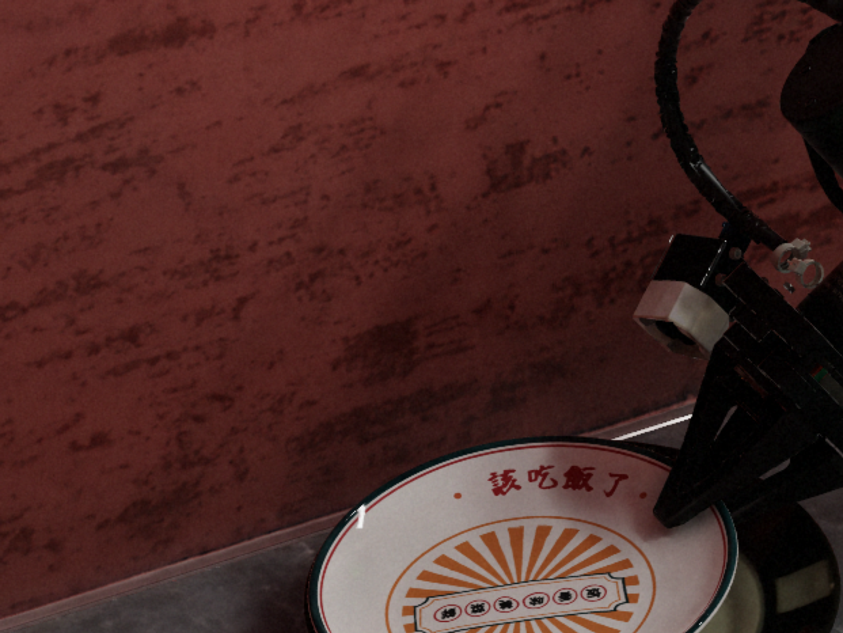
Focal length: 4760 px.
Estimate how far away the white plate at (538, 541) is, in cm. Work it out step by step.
Real size ≈ 18.0 cm
Edges: (308, 608), (736, 537)
Size in the image = sqrt((736 - 308)^2 + (608 - 537)^2) = 434 px
Depth = focal length * real size / size in the image = 4760 * 18.0 / 434 = 197.4 cm
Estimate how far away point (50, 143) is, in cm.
200.1
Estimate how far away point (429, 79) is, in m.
2.08
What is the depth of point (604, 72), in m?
2.12
